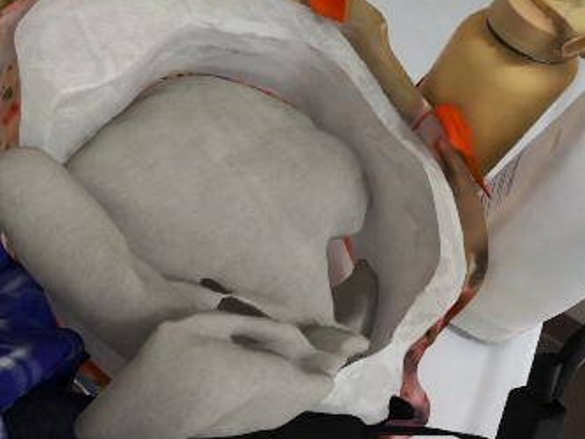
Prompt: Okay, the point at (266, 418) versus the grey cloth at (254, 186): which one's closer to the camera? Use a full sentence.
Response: Between the point at (266, 418) and the grey cloth at (254, 186), the one more in the foreground is the point at (266, 418).

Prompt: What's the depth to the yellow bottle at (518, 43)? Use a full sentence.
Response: As far as I can tell, the yellow bottle at (518, 43) is 40.7 centimeters from the camera.

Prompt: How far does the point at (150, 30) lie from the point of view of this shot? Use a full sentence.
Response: Seen from the camera, the point at (150, 30) lies at a depth of 44.0 centimeters.

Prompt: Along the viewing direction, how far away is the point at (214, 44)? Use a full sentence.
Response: The camera is separated from the point at (214, 44) by 48.9 centimeters.

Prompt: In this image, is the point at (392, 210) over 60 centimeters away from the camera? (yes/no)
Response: No

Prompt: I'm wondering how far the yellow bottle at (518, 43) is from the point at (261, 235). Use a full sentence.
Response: The yellow bottle at (518, 43) lies at a distance from the point at (261, 235) of about 21.8 centimeters.

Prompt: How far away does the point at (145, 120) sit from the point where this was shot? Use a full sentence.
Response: The estimated depth of the point at (145, 120) from the camera is 41.2 centimeters.

